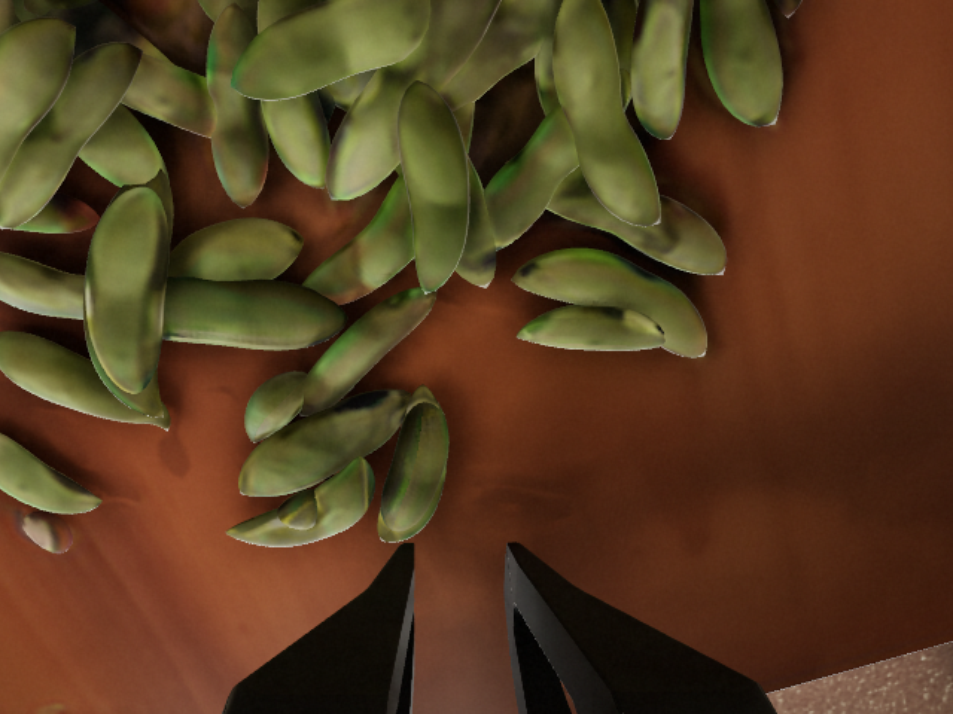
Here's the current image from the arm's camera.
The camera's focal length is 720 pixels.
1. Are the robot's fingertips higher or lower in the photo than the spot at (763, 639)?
In the photo, the robot's fingertips appear higher than the spot at (763, 639).
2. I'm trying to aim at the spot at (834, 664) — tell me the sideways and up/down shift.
Go 9.5 cm to the right and 3.5 cm down.
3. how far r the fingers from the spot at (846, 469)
It measures 8.9 cm.
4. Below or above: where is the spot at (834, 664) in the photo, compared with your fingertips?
In the photo, the spot at (834, 664) is below the fingertips.
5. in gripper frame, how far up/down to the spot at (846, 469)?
The up/down offset of the spot at (846, 469) from the tool axis, in the gripper frame, is 2.1 cm up.
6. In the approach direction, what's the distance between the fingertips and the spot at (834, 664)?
0.7 cm ahead.
